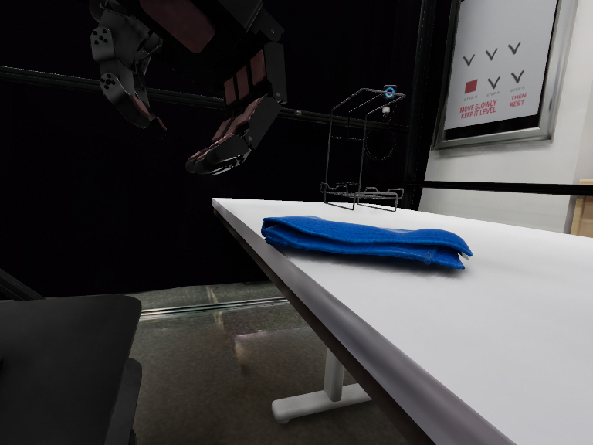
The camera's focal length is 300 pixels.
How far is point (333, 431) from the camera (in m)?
0.815
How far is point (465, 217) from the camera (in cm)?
174.3
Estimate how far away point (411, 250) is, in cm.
20.7
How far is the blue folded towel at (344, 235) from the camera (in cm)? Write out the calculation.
True size ~ 15.9 cm
Edges: (261, 225), (471, 251)
Size in the image = sqrt((471 - 261)**2 + (251 - 225)**2) = 212 px
Distance = focal length * true size / size in the image = 300 * 15.9 / 212 = 22.5 cm
